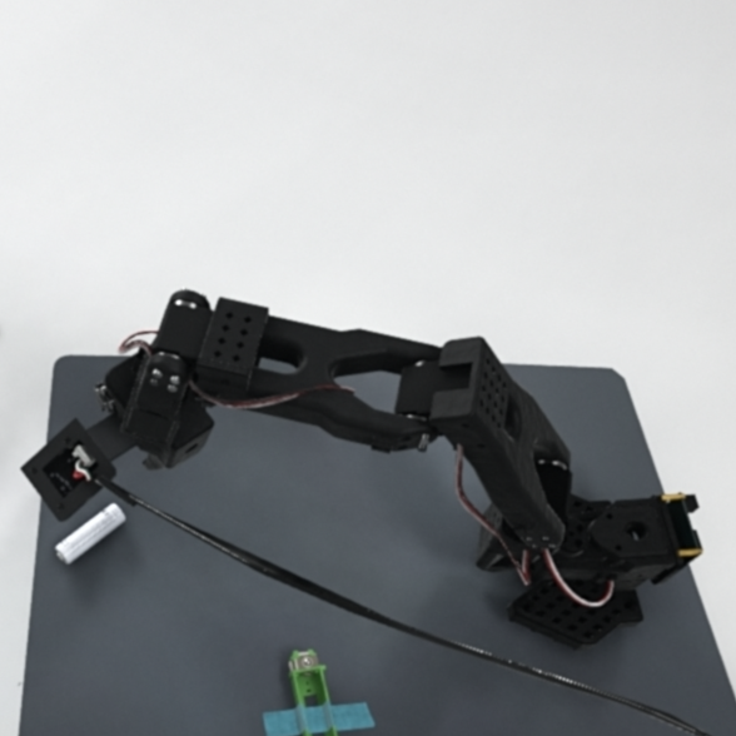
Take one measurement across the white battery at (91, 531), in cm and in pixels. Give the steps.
Physical size ≈ 5.1 cm
Edges: (58, 557), (121, 510)
Size in the image = √((121 - 58)² + (557 - 510)²) = 79 px
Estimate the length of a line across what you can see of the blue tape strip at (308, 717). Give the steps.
Physical size ≈ 6.8 cm
Edges: (264, 723), (369, 711)
Size in the image = √((369 - 264)² + (723 - 711)²) = 106 px
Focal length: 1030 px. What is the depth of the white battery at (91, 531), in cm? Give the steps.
Depth = focal length · physical size / size in the image = 1030 · 5.1 / 79 = 66.5 cm
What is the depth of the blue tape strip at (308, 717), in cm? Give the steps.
Depth = focal length · physical size / size in the image = 1030 · 6.8 / 106 = 66.1 cm
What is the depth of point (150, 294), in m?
0.81
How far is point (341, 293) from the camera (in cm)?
82.7
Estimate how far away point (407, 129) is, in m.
0.92
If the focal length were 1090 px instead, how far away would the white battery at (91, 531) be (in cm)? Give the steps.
Depth = focal length · physical size / size in the image = 1090 · 5.1 / 79 = 70.4 cm
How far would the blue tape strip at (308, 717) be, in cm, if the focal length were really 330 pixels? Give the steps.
Depth = focal length · physical size / size in the image = 330 · 6.8 / 106 = 21.2 cm
